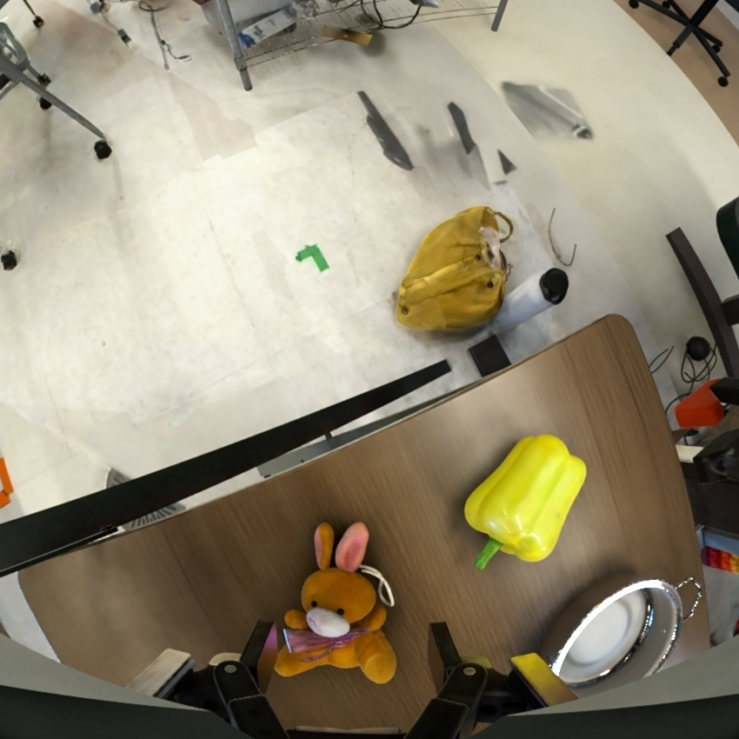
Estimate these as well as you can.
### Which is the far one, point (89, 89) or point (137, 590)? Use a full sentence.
Ranking point (89, 89) and point (137, 590) by depth, the farther comes out as point (89, 89).

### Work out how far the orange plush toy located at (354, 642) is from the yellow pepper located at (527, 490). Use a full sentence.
The straight-line distance between the orange plush toy located at (354, 642) and the yellow pepper located at (527, 490) is 0.110 meters.

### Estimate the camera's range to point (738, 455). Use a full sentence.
Point (738, 455) is at a depth of 0.186 meters.

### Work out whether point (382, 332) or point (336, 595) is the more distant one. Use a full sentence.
Ranking point (382, 332) and point (336, 595) by depth, the farther comes out as point (382, 332).

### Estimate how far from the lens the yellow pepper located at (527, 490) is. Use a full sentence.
The yellow pepper located at (527, 490) appears at a camera distance of 0.167 meters.

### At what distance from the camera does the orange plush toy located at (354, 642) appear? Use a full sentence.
The orange plush toy located at (354, 642) has a depth from the camera of 0.169 meters.

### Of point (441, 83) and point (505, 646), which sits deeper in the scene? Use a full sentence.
Comparing point (441, 83) with point (505, 646), the object at greater depth is point (441, 83).

